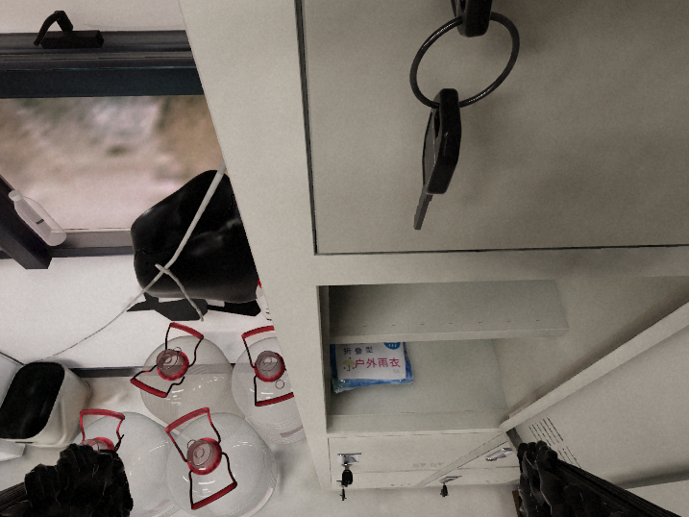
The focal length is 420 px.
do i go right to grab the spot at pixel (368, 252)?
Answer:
yes
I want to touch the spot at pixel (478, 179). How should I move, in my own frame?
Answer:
2.3in right / 1.8in up / 4.2in forward
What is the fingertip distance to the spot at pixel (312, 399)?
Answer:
14.9in
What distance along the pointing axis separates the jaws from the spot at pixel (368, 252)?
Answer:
5.7in
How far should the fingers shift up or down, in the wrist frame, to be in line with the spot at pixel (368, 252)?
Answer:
0.3in up
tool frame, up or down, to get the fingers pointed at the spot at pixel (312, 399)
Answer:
down
